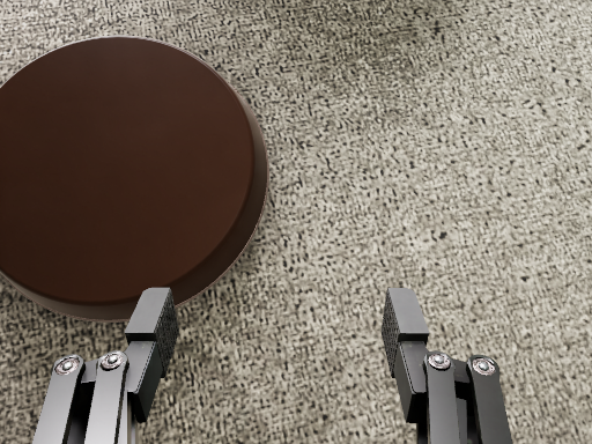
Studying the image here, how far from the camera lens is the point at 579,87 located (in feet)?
0.857

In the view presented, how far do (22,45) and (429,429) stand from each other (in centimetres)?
28.7

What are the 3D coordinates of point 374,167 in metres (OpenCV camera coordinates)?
(0.044, -0.031, 0.243)

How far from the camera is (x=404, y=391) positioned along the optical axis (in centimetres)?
10.8

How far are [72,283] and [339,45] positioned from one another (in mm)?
196

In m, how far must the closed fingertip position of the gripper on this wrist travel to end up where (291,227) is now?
0.107

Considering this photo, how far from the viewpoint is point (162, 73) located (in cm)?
22.8

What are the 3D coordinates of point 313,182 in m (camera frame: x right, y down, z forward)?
(0.010, -0.022, 0.239)

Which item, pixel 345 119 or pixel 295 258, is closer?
pixel 295 258

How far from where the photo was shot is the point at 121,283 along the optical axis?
201 millimetres

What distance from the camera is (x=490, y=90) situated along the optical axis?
0.846ft

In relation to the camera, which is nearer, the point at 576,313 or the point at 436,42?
the point at 576,313

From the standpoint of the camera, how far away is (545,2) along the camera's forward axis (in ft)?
0.902

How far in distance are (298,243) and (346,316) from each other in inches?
1.77

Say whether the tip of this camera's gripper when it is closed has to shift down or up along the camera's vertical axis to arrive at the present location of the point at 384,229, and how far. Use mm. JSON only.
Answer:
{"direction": "up", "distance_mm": 24}

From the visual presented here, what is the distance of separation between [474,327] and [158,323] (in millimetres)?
170

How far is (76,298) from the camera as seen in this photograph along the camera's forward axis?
0.650ft

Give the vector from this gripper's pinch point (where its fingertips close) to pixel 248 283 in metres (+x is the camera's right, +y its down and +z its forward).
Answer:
(-0.020, 0.004, 0.095)

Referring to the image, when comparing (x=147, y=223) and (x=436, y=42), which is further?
(x=436, y=42)

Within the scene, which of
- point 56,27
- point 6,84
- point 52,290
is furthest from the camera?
point 56,27

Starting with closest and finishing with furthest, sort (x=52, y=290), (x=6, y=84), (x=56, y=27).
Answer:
1. (x=52, y=290)
2. (x=6, y=84)
3. (x=56, y=27)

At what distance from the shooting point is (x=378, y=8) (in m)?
0.268

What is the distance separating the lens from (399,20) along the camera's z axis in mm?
267

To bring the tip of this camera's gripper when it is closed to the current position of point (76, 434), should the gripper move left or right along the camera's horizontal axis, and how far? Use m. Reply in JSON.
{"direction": "left", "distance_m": 0.048}

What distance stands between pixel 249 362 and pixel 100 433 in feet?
0.428

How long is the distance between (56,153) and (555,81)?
0.283 metres

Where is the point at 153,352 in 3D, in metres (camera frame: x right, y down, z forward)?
(-0.037, 0.033, 0.112)
